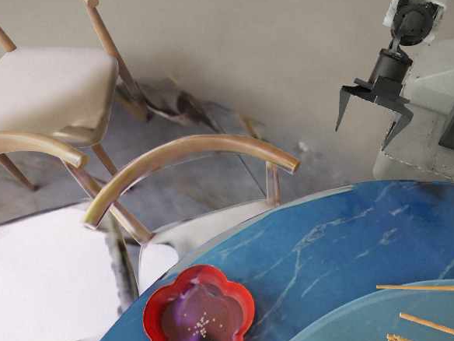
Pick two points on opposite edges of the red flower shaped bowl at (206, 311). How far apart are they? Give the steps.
Physical size: about 18.2 cm
Edges: (143, 324), (253, 317)
Size in pixels = sqrt((253 - 143)^2 + (324 - 317)^2) = 110 px
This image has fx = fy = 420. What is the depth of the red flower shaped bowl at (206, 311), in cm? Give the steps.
Depth = focal length * physical size / size in pixels = 420 * 18.2 / 110 = 69.5 cm
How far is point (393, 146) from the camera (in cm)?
151.3
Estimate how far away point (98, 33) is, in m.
1.427
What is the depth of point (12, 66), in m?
1.477
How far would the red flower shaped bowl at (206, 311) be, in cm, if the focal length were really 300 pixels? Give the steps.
Depth = focal length * physical size / size in pixels = 300 * 18.2 / 110 = 49.6 cm
